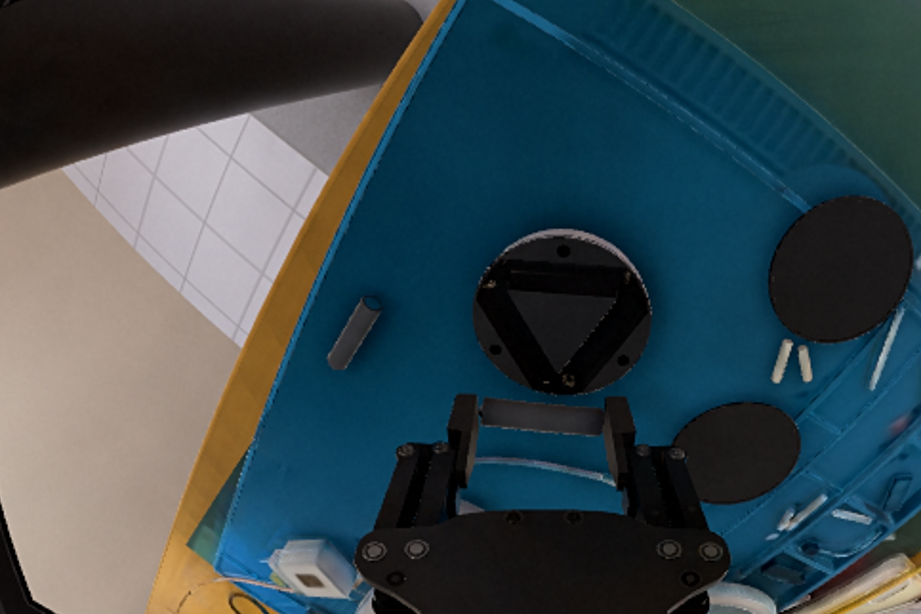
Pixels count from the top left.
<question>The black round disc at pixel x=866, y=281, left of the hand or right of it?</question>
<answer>Right.</answer>
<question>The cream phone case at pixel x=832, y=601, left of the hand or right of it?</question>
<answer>Right.</answer>
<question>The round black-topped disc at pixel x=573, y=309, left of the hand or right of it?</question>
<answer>Right.</answer>
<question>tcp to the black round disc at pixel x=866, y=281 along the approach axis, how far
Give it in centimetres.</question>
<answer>Around 2.8 centimetres.</answer>
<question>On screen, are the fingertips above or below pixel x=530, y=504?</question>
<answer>Above.</answer>
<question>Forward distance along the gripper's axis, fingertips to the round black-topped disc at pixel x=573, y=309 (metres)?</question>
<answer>Around 0.024 metres.</answer>
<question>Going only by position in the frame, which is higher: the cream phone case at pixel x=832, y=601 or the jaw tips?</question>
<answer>The jaw tips.</answer>
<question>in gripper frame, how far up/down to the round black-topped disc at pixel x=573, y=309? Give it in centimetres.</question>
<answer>Up by 3.0 centimetres.</answer>
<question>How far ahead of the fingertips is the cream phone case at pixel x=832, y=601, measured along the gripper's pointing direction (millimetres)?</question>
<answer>Around 13 millimetres.</answer>
